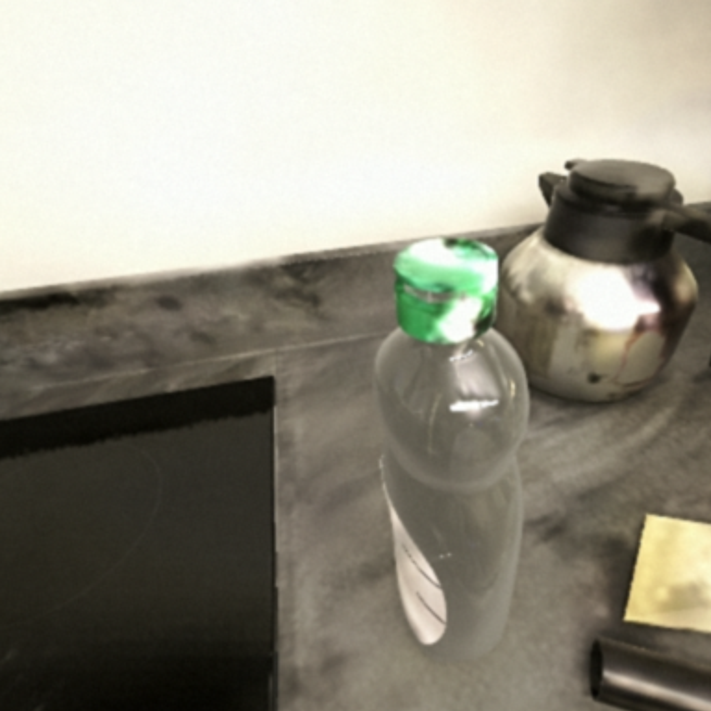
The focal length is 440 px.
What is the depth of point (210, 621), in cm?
26.8
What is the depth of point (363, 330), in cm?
50.0
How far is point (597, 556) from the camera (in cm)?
29.7
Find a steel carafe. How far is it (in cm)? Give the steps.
Location: (619, 269)
Edge pixels: (588, 403), (670, 172)
Apparent span = sqrt((670 - 588)^2 + (403 - 172)^2) = 245 px
Real span ≈ 19.6 cm
Depth = focal length * real span / apparent span = 440 * 19.6 / 245 = 35.2 cm
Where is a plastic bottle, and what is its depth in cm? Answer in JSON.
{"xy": [474, 391], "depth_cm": 13.0}
